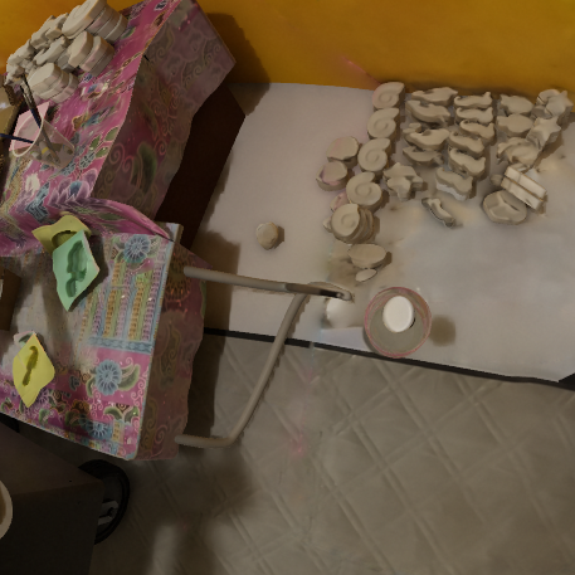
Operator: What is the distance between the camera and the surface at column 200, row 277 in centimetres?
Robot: 61.6 centimetres
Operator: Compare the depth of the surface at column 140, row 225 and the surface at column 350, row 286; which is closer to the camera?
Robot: the surface at column 140, row 225
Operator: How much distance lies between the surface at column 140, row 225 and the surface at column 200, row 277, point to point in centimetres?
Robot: 12.1 centimetres
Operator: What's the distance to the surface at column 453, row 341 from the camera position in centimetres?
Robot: 62.5 centimetres
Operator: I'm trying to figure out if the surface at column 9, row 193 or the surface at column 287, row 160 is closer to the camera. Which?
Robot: the surface at column 9, row 193
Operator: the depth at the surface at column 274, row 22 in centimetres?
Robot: 68.7 centimetres
